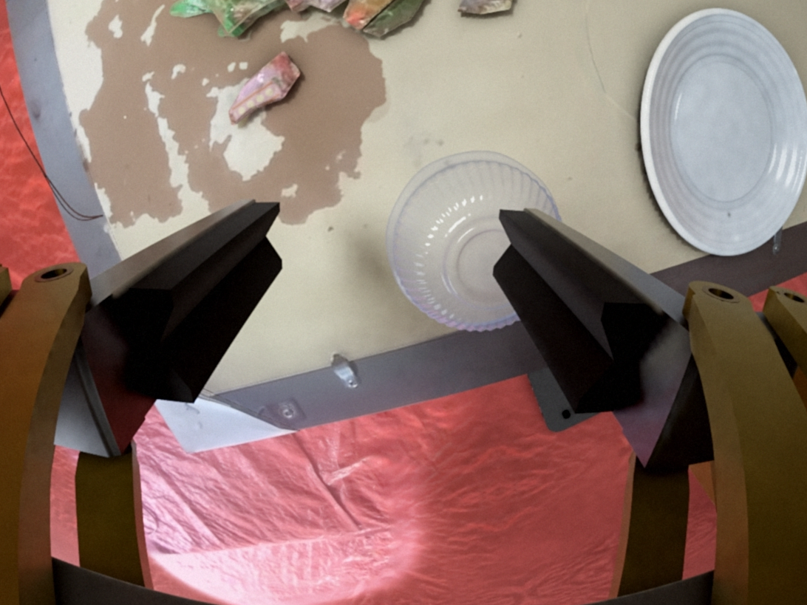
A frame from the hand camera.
range to the pink wrapped candy seen at x=276, y=76 - 15.7 centimeters
sideways and up-down end effector shift to the green wrapped candy seen at x=400, y=7 - 0.4 centimeters to the right, 8.2 centimeters up
the white plate seen at x=756, y=154 alignment move from the tool axis - 20.0 centimeters to the right, 3.8 centimeters up
the pink wrapped candy seen at x=276, y=76 side relative to gripper (left/right) - left
the green wrapped candy seen at x=400, y=7 axial distance ahead of gripper - 5.5 centimeters
the surface at x=691, y=219 left-right relation to gripper - right
fingers-to-pink wrapped candy seen at x=276, y=76 vertical offset, gripper frame - 5.4 centimeters up
